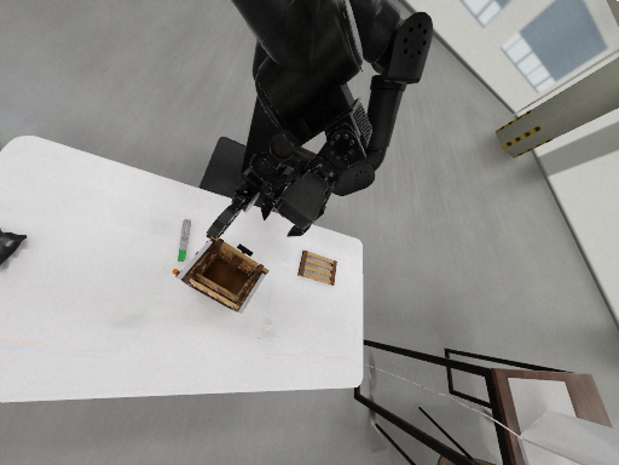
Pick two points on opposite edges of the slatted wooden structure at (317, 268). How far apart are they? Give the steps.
Real size ≈ 10.4 cm
Edge pixels: (315, 280), (321, 256)
Size in pixels = sqrt((321 - 315)^2 + (280 - 256)^2) = 25 px
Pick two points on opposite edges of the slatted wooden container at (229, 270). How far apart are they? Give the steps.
Real size ≈ 12.9 cm
Edge pixels: (204, 258), (251, 284)
Size in pixels = sqrt((251 - 204)^2 + (284 - 258)^2) = 54 px
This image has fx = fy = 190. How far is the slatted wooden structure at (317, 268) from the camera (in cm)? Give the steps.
Distance from the camera = focal length * real size / size in pixels = 190 * 10.4 / 25 = 79.0 cm
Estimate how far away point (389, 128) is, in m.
0.532
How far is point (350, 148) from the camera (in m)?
0.225
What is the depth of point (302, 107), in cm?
23.9
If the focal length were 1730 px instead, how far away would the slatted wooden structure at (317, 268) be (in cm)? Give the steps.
Distance from the camera = focal length * real size / size in pixels = 1730 * 10.4 / 25 = 719.7 cm
